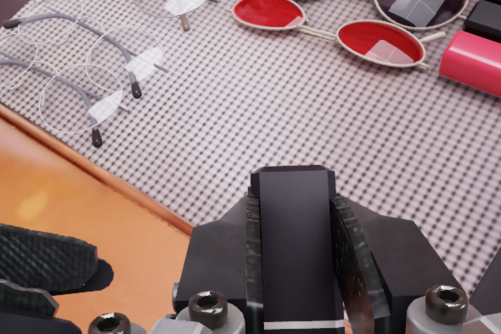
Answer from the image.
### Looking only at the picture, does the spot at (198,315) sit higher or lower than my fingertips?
lower

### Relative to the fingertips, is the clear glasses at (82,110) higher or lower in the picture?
higher

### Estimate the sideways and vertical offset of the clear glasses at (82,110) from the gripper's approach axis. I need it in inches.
left: 4.4 in / down: 0.4 in

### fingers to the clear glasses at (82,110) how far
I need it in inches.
7.8 in

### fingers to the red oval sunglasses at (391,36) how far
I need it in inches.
7.2 in

